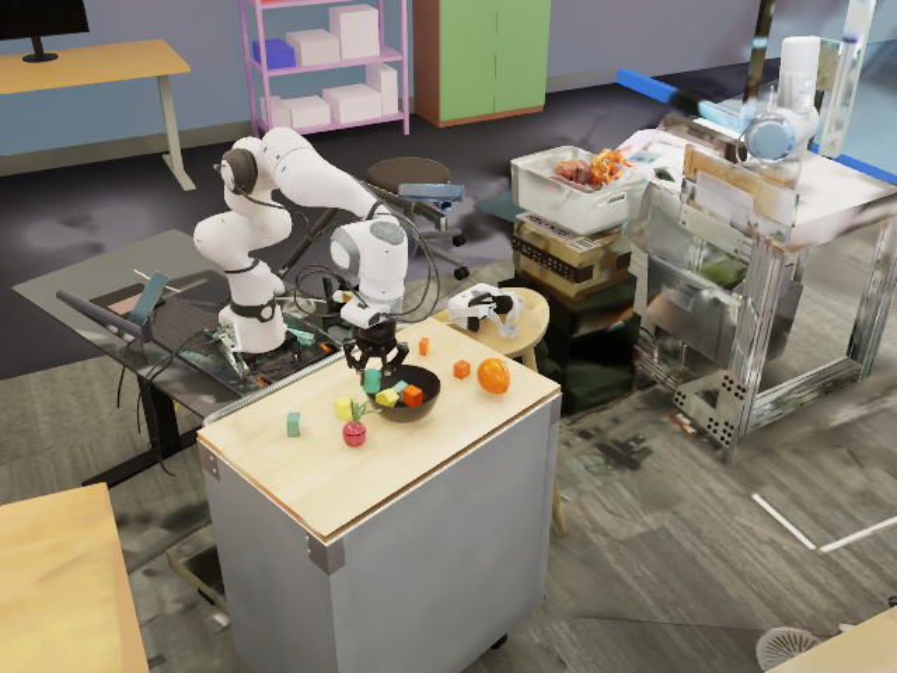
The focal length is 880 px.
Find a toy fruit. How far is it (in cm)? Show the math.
Position in the image: (491, 368)
Opposite edges: (493, 357), (493, 395)
Size in pixels = 395 - 357 = 38 px
Actual size: about 8.6 cm
Depth = focal length * actual size / size in pixels = 880 * 8.6 / 38 = 199.2 cm
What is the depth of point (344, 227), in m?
1.721
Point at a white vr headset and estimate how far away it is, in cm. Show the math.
Position in the image: (495, 304)
Opposite edges: (449, 300), (516, 317)
Size in pixels = sqrt((516 - 449)^2 + (317 - 300)^2) = 69 px
Actual size: about 20.2 cm
Depth = focal length * actual size / size in pixels = 880 * 20.2 / 69 = 257.6 cm
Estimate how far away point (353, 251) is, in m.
1.684
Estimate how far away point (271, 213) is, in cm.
221.1
